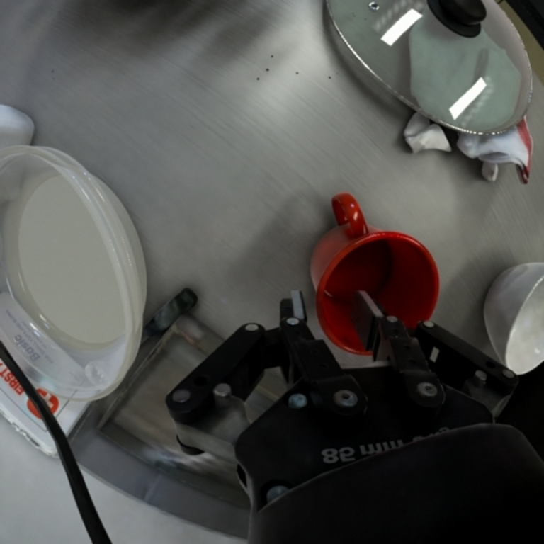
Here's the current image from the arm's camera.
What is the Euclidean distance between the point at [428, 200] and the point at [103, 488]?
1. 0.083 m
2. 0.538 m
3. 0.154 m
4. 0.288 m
2
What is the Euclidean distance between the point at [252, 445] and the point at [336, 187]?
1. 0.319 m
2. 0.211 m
2
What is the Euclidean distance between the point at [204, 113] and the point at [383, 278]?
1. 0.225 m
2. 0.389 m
1
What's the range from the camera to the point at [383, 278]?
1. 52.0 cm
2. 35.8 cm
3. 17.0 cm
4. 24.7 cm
4
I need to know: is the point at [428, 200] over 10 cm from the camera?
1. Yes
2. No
1
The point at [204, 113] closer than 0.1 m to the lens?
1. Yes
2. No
2
